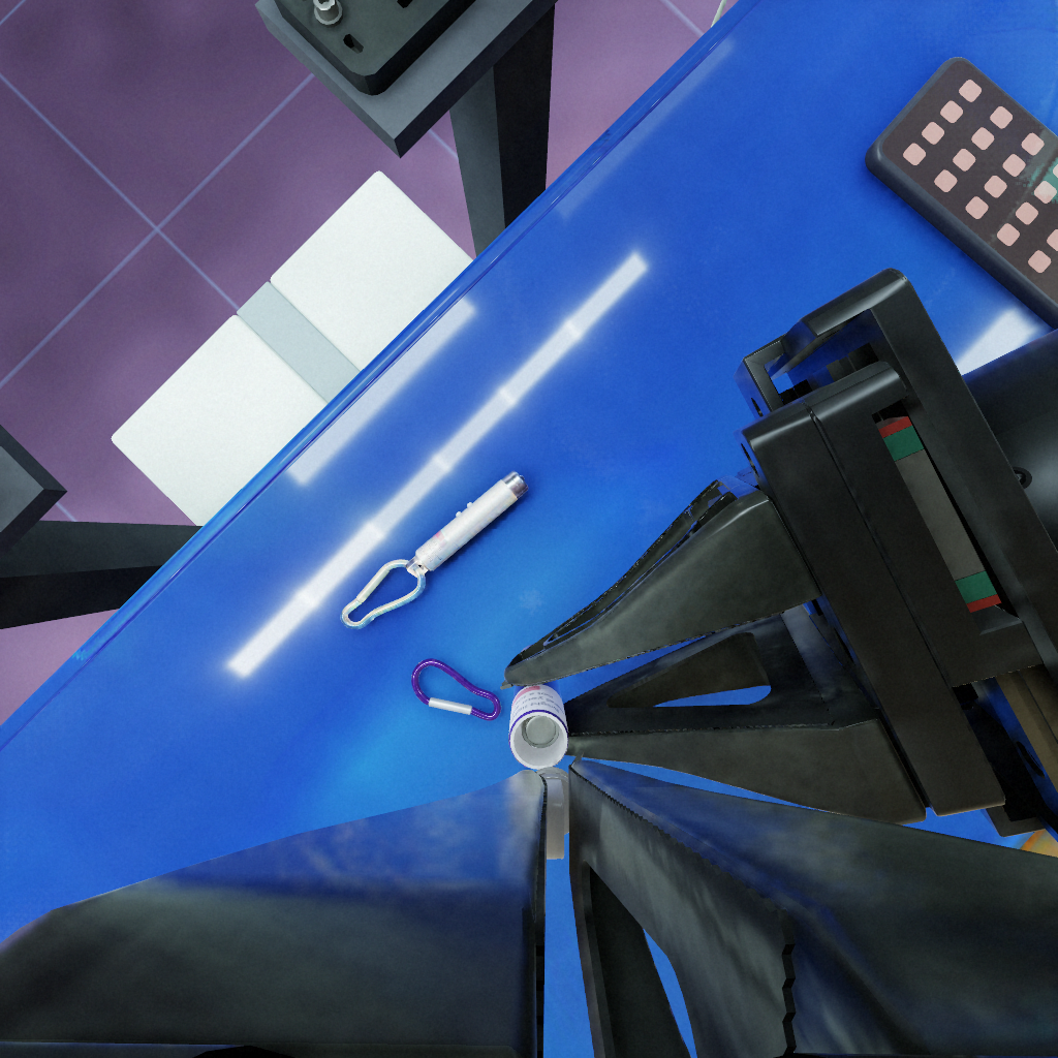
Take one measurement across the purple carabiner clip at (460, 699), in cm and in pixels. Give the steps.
True size: about 4.6 cm
Endpoints: (413, 670), (493, 720)
Size in pixels = sqrt((493 - 413)^2 + (720 - 670)^2) = 94 px
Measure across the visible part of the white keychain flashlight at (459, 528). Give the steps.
True size: about 6.3 cm
Endpoints: (421, 561), (522, 476)
Size in pixels = sqrt((522 - 421)^2 + (561 - 476)^2) = 132 px
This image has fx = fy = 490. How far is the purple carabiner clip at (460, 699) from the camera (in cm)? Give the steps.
Depth = focal length * true size / size in pixels = 490 * 4.6 / 94 = 24.0 cm
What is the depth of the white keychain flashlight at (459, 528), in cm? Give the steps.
Depth = focal length * true size / size in pixels = 490 * 6.3 / 132 = 23.4 cm
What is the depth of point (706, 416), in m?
0.244
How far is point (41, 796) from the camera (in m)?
0.241
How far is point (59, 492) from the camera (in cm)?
24.0
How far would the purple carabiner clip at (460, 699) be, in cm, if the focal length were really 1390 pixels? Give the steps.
Depth = focal length * true size / size in pixels = 1390 * 4.6 / 94 = 68.0 cm
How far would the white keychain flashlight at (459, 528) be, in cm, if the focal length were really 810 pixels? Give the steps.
Depth = focal length * true size / size in pixels = 810 * 6.3 / 132 = 38.7 cm
